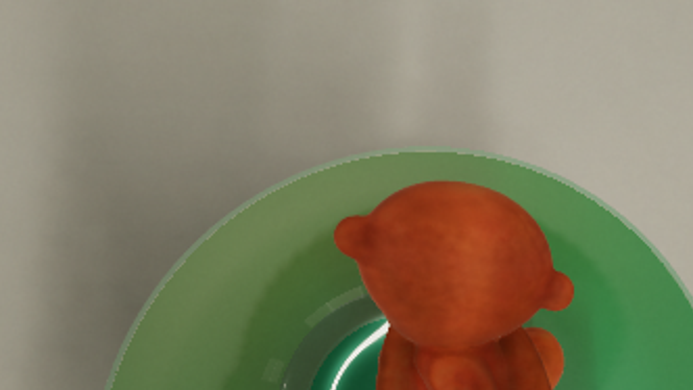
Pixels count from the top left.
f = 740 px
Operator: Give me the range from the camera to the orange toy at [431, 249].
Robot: Roughly 18.0 centimeters from the viewpoint.
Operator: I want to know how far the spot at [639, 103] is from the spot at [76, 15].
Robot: I get 19.9 centimeters.
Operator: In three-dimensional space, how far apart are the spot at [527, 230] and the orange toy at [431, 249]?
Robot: 2.5 centimeters
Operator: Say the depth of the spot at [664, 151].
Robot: Its depth is about 26.2 centimeters.
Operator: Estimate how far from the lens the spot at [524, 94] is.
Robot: About 26.5 centimeters.
